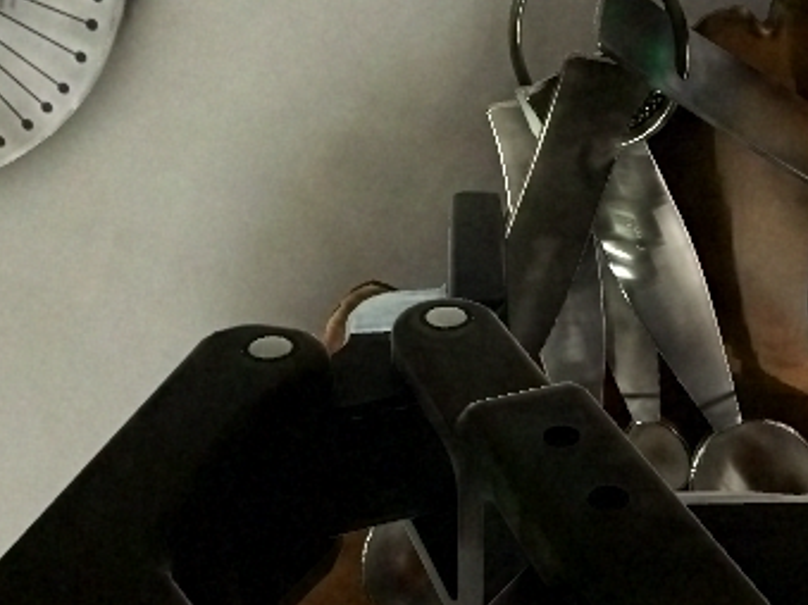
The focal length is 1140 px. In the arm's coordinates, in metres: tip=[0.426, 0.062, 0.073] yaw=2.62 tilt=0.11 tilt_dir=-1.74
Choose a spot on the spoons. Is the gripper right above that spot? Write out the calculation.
Spoons: at (568, 303)
Going straight down, the gripper lands at: (639, 208)
Gap right in the image ≈ -0.010 m
Gap up in the image ≈ -0.022 m
Image right, in the arm's axes = (cos(yaw), sin(yaw)) = (cos(2.62), sin(2.62)) = (-0.867, 0.498)
Image up, in the arm's axes = (-sin(yaw), cos(yaw)) = (-0.498, -0.867)
Move = gap right · image right + gap up · image up = -0.010 · (-0.867, 0.498) + (-0.022) · (-0.498, -0.867) = (0.020, 0.014) m
Goal = tip + move = (0.426, 0.062) + (0.020, 0.014) = (0.446, 0.076) m
Distance to move = √(0.020² + 0.014²) = 0.024 m
Lined up (within 0.02 m)? 0.024 ≥ 0.02, so no
